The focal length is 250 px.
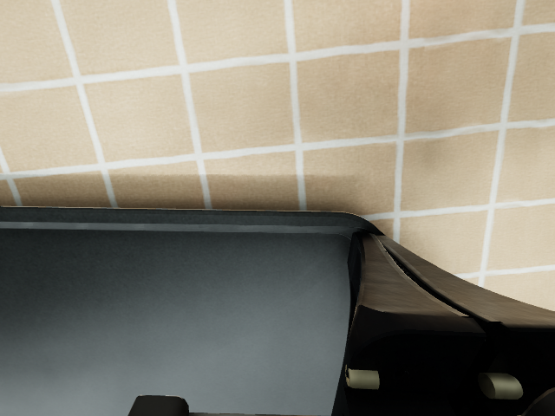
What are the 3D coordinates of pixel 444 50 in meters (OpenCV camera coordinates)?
(0.071, -0.067, 0.105)

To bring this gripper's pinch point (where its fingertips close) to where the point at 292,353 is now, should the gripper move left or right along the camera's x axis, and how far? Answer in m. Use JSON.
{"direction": "left", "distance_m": 0.034}

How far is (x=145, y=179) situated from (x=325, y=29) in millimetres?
106

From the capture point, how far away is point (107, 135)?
0.377 feet

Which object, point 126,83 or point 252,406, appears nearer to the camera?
point 126,83

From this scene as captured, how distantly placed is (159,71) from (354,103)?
0.285 feet

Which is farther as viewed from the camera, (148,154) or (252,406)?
(252,406)

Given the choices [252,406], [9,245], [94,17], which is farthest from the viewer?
[252,406]

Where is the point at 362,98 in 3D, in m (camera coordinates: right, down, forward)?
(0.038, -0.049, 0.110)

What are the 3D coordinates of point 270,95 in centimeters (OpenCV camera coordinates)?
(-0.3, -5.0, 11.0)

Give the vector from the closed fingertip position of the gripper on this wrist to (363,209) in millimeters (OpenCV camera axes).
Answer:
(1, -18, 2)

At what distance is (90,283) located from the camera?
5.16 inches

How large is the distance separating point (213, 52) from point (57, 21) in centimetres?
6.5

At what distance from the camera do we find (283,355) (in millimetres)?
143

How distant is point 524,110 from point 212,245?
159 mm

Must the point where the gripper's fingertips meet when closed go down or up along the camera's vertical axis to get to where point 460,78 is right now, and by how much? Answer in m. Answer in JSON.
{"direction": "up", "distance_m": 0.075}

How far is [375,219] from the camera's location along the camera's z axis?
0.13 m

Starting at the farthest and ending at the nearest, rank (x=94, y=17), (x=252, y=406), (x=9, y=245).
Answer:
(x=252, y=406) > (x=9, y=245) > (x=94, y=17)

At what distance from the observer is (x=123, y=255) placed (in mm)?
127

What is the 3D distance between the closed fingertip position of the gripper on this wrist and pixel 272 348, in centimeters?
7.9

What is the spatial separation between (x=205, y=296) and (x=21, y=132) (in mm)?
117

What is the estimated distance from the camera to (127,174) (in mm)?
120

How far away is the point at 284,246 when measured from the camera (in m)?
0.13

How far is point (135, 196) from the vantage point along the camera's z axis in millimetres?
123

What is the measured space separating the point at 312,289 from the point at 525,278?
11.8cm

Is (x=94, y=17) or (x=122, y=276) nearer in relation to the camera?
(x=94, y=17)

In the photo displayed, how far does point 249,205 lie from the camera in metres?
0.12
